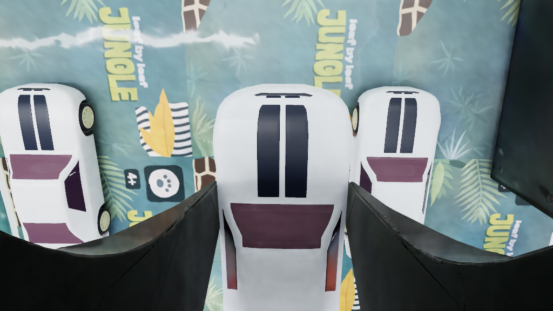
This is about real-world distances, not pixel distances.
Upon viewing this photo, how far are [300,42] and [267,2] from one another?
33 millimetres

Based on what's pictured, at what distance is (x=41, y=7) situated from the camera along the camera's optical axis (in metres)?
0.227

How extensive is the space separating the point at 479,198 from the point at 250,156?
219mm

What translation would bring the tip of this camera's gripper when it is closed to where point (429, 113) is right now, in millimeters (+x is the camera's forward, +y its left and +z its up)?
(81, -95, 36)

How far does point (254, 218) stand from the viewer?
0.137 metres

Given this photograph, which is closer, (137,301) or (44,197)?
(137,301)

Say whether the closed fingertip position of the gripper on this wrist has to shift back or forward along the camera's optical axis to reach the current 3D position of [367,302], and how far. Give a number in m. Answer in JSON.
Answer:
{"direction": "back", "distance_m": 0.030}

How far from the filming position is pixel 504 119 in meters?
0.241

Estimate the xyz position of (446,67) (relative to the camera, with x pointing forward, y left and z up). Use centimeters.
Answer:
(23.9, -11.5, 6.0)

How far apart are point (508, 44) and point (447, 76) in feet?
0.139

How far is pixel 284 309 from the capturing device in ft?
0.465

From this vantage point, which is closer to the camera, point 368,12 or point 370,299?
point 370,299

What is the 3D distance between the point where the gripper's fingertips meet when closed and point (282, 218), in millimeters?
17

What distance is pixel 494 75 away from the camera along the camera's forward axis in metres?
0.241

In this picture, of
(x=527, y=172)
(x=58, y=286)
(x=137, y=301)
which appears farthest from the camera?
(x=527, y=172)

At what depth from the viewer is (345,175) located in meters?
0.135

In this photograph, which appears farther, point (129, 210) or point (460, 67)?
point (129, 210)

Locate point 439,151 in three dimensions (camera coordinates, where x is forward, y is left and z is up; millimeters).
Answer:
(259, -120, 3)

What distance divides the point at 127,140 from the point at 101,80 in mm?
45

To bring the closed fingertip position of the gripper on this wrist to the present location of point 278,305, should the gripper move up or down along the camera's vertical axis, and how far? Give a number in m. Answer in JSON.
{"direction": "down", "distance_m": 0.051}

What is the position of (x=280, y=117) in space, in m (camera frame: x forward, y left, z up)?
(0.129, -0.001, 0.014)

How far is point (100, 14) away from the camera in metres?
0.228

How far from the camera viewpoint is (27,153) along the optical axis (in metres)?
0.231

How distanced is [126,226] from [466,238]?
270mm

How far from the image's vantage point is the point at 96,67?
239 millimetres

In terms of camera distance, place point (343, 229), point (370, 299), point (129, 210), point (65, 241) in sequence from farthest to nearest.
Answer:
point (129, 210) > point (65, 241) > point (343, 229) > point (370, 299)

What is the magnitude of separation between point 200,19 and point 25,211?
6.69 inches
